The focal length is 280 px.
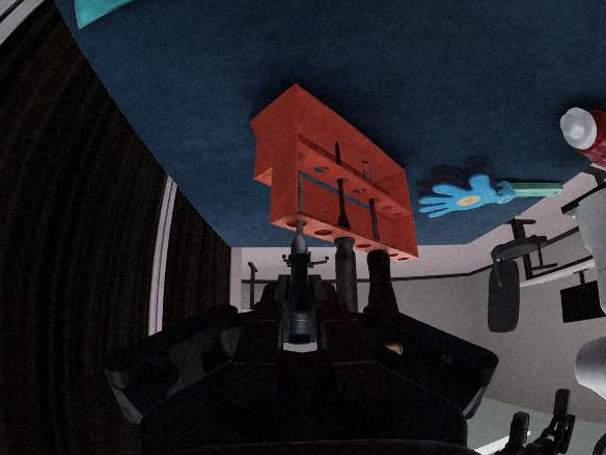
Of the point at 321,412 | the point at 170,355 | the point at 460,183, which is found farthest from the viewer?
the point at 460,183

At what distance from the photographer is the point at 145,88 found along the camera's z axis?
0.18 m

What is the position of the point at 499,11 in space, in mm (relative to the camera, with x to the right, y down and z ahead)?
(129, -141, 107)

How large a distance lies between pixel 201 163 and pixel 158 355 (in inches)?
10.05

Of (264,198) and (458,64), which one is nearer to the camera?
(458,64)

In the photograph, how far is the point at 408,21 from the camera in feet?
0.43

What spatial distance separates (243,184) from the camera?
34.0 centimetres

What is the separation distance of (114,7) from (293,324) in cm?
20.6

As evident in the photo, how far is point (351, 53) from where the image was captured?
162 mm

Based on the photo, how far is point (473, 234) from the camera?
1.804 feet

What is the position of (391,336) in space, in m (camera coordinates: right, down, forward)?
(0.033, 0.040, 0.093)

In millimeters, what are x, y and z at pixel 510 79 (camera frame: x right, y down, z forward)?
(172, -123, 159)

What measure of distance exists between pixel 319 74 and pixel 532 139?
25.4cm

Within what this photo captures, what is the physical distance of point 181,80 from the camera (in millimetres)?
176

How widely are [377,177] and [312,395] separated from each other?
0.948 feet

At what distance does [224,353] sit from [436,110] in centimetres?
24.2

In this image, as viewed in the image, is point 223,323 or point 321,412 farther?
point 223,323

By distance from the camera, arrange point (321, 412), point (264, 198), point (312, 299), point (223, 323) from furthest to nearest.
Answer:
point (264, 198) > point (312, 299) > point (223, 323) > point (321, 412)

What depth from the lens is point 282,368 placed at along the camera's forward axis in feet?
0.24

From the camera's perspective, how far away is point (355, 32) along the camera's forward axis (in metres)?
0.14

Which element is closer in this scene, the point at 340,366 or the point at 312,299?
the point at 340,366

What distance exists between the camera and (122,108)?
193 millimetres

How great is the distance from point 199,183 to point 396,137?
241 millimetres
